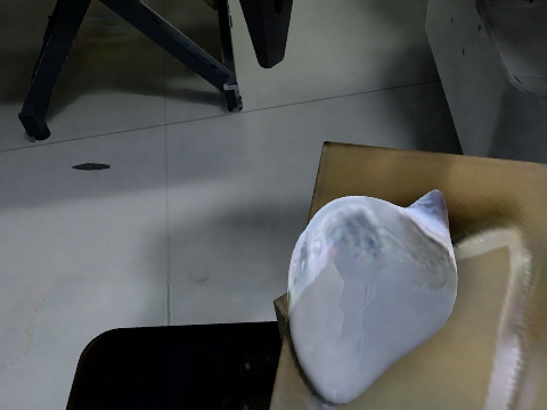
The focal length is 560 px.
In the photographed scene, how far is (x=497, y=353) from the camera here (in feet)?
0.65

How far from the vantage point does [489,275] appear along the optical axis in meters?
0.22

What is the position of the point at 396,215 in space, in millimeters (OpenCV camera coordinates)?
(44, 4, 200)

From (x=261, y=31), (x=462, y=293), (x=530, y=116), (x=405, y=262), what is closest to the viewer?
(x=261, y=31)

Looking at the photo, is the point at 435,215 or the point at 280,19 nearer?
the point at 280,19

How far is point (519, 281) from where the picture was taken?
0.22m

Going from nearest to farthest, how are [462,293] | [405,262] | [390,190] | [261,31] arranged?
[261,31], [405,262], [462,293], [390,190]

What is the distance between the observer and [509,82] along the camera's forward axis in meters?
0.59

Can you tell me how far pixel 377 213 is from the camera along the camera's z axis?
7.61 inches

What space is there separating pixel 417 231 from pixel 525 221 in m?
0.07

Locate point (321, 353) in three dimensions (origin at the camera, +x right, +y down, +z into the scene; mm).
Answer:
(16, 50, 188)

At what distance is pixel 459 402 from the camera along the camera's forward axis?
18.7cm

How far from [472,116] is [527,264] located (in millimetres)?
551

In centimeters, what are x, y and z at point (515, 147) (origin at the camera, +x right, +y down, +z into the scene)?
(27.2, -6.5, 62.2)

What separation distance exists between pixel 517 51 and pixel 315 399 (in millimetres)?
552

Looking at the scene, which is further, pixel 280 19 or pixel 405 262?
pixel 405 262

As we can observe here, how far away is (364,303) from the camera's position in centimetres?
18.3

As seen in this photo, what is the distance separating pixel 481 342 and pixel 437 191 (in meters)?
0.06

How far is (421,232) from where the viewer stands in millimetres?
202

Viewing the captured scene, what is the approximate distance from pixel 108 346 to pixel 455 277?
44.8 cm

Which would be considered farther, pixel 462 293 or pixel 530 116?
pixel 530 116

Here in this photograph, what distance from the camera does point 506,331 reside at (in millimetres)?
203

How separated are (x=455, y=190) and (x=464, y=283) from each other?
0.05 meters
